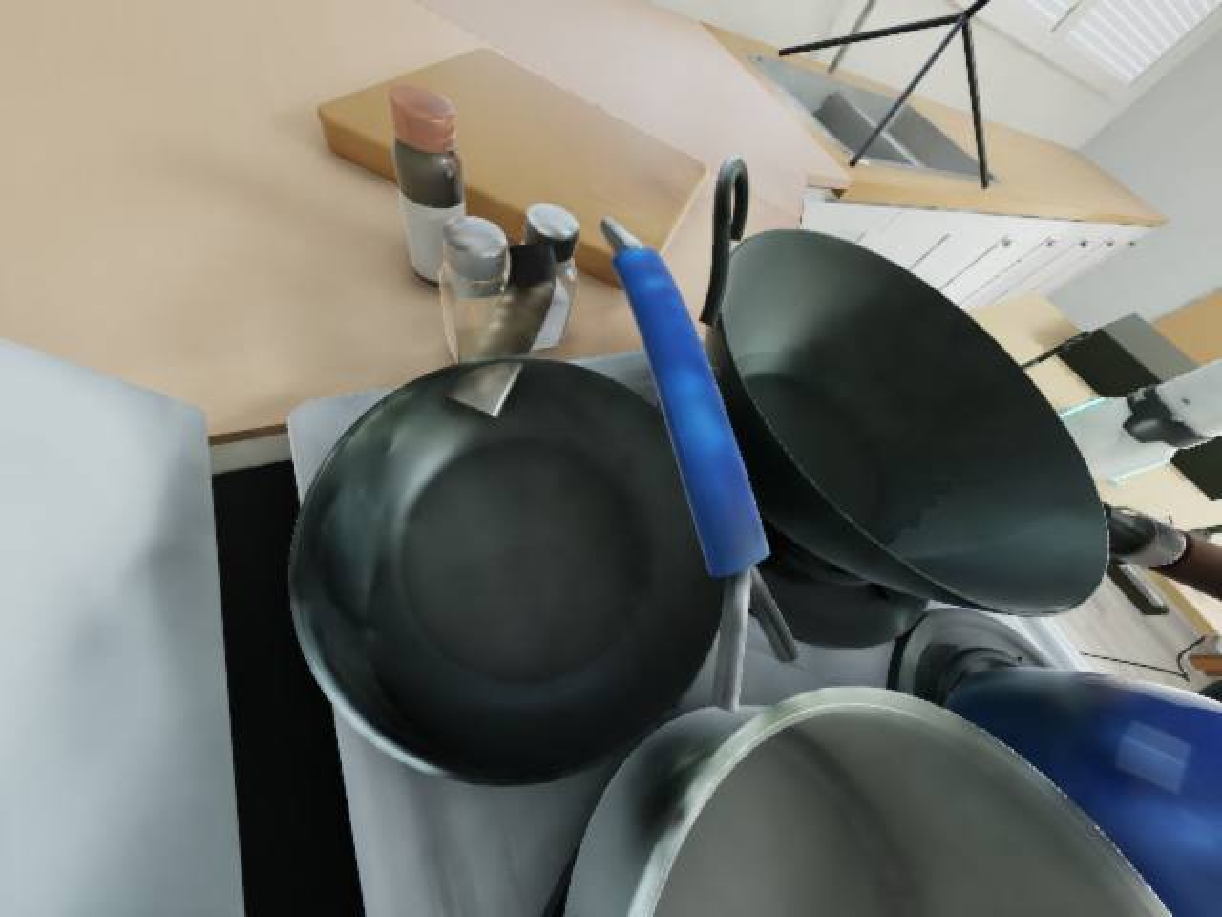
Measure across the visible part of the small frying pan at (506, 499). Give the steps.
Actual size: about 16.4 cm
Edges: (387, 395), (625, 750)
Apparent size = sqrt((625 - 387)^2 + (750 - 395)^2) = 427 px
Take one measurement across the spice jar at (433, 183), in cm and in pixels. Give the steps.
Actual size: about 3.8 cm
Edges: (399, 188), (462, 179)
Apparent size = sqrt((462 - 399)^2 + (188 - 179)^2) = 64 px
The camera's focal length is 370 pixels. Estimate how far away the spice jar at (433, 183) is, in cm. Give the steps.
Distance = focal length * actual size / apparent size = 370 * 3.8 / 64 = 22.0 cm
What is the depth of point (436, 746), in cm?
11.6
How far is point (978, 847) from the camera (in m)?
0.12
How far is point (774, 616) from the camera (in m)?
0.11
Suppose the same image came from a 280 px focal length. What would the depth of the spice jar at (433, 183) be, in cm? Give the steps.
Distance = focal length * actual size / apparent size = 280 * 3.8 / 64 = 16.6 cm
